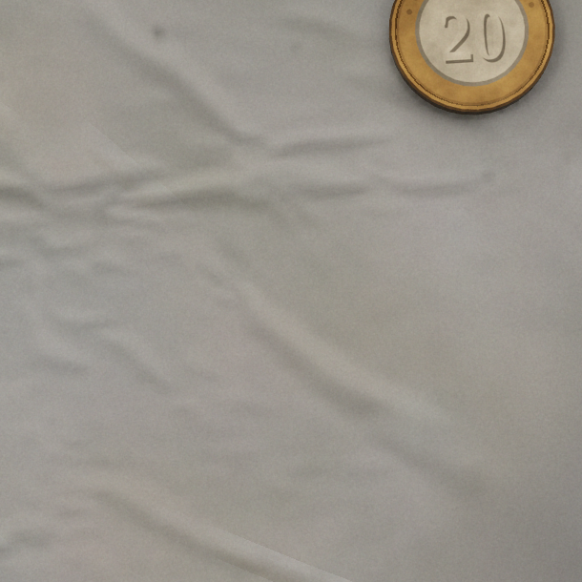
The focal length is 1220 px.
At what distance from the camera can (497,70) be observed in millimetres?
217

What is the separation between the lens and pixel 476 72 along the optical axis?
217mm

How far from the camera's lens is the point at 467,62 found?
0.714 ft

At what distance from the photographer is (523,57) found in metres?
0.217

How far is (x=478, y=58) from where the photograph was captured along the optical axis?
8.56 inches

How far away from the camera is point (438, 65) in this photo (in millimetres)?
218

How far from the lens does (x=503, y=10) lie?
0.716 ft

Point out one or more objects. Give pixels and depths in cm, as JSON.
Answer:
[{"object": "gold rimmed coin", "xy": [471, 0], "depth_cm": 21.9}]
